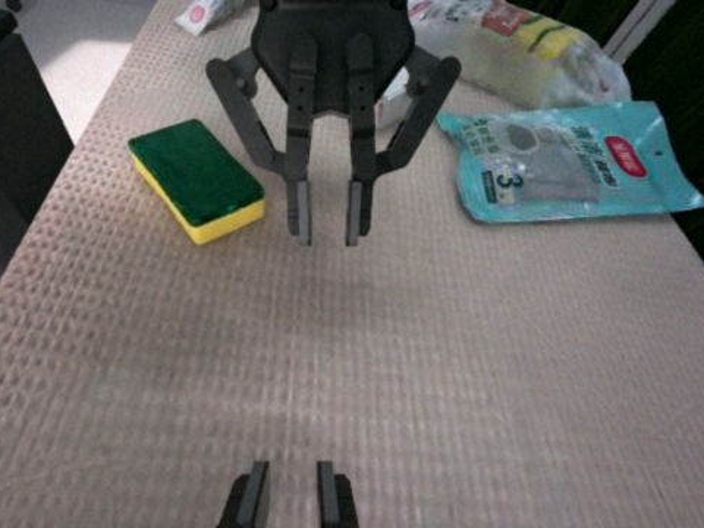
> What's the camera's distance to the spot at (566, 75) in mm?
Approx. 475 millimetres
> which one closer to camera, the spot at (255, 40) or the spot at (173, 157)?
The spot at (255, 40)
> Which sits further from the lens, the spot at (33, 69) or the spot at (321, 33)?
The spot at (33, 69)
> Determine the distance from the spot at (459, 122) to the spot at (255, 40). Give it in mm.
Approx. 303 millimetres
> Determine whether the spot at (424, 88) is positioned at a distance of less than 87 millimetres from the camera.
No
